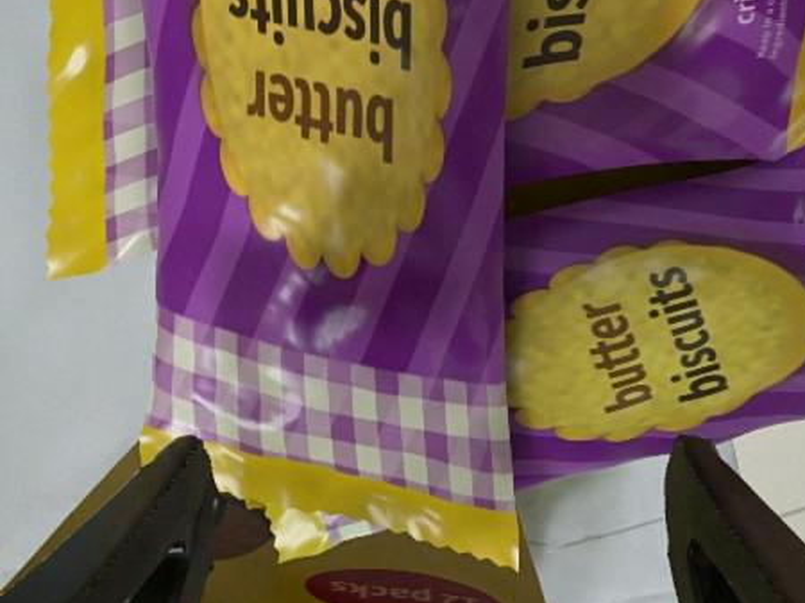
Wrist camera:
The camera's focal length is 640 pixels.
How far must I translate sideways so my jaws align with the spot at (x=424, y=501)? Measure in inches. Return JSON. Use signs: + is left. -> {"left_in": 0.2}
What is the projected distance from the fingertips to the spot at (x=424, y=501) along the approach direction? Measure in inches. Return JSON. -> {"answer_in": 0.8}
Determine the axial distance between the fingertips and the spot at (x=616, y=263). Measure in inches. Return JSON. -> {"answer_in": 2.1}
Determine how far the end effector tips are from the spot at (x=523, y=258). Measure in inches. Return JSON. -> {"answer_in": 2.3}
Which way is the spot at (x=616, y=263), left or right of the gripper jaws? Return JSON. -> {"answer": "right"}
